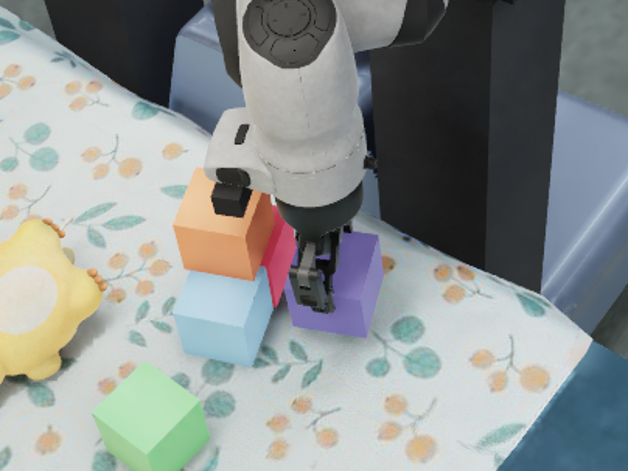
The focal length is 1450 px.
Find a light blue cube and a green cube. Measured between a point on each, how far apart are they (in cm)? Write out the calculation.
Light blue cube: pixel (235, 334), depth: about 134.8 cm
Green cube: pixel (165, 423), depth: about 129.1 cm
Offset across the image: about 10.4 cm
Depth offset = 134.8 - 129.1 = 5.7 cm
Total distance = sqrt(offset across the image^2 + depth offset^2) = sqrt(10.4^2 + 5.7^2) = 11.9 cm
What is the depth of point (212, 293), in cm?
135.9
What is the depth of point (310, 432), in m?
1.337
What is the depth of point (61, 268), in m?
1.383
